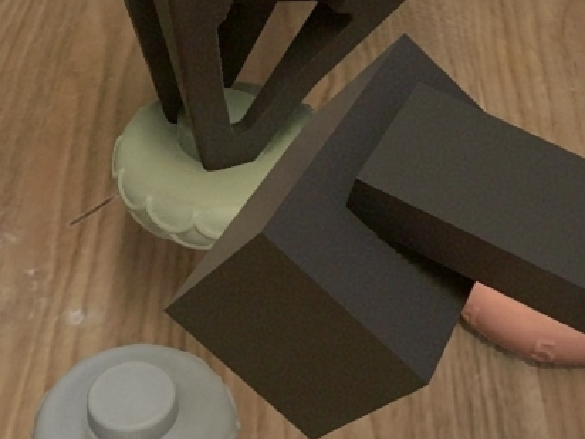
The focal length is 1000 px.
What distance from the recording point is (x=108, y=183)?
1.392ft

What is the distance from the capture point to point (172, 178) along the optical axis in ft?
0.93

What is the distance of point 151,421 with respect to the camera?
28.4cm

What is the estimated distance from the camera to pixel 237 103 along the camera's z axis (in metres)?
0.29

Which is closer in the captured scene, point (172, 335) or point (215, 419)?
point (215, 419)

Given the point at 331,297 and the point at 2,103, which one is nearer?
the point at 331,297

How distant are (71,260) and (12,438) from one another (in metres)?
0.08

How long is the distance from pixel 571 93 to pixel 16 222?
0.26 m

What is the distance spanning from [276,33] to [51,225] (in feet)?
0.55

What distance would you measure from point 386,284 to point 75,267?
296mm

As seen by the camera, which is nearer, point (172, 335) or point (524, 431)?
point (524, 431)

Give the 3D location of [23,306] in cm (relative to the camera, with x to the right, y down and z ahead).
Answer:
(-10.0, 3.2, 37.3)

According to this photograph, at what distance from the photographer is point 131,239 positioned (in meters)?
0.40

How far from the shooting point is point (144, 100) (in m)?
0.47

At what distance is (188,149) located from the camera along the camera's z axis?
288mm

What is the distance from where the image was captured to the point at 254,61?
1.613 ft

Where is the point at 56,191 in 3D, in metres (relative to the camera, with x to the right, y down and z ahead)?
(-0.099, -0.012, 0.421)
